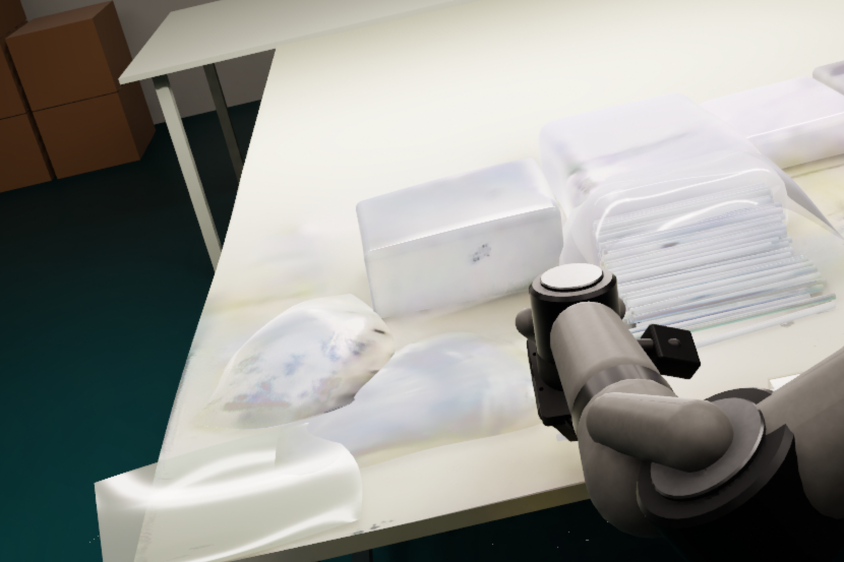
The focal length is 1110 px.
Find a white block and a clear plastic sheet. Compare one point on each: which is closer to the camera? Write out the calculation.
White block: pixel (470, 234), depth ≈ 134.1 cm
Clear plastic sheet: pixel (306, 496), depth ≈ 104.7 cm
Comparison: 104.7 < 134.1
Closer to the camera: clear plastic sheet
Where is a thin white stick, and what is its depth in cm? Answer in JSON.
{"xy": [799, 315], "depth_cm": 117.0}
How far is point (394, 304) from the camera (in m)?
1.386
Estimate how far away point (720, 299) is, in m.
1.213
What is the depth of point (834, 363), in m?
0.515
